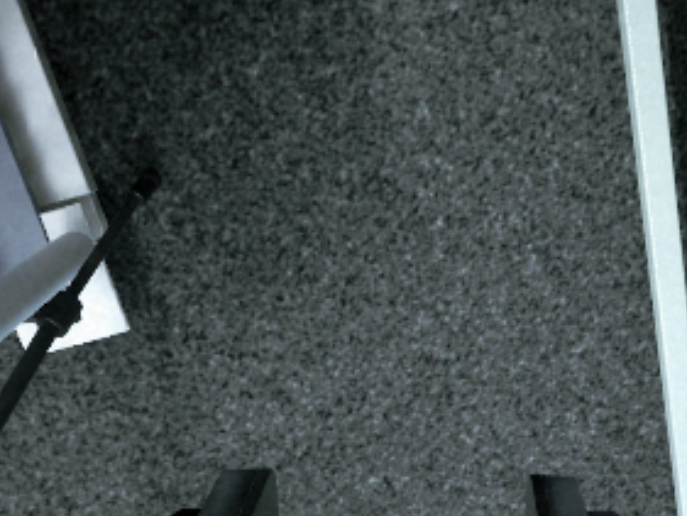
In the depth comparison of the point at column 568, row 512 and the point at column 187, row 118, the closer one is the point at column 568, row 512.
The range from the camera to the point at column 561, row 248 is 0.88 metres.
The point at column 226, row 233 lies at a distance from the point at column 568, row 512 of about 0.80 metres.
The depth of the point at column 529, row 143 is 0.86 metres.
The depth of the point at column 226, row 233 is 0.89 metres.
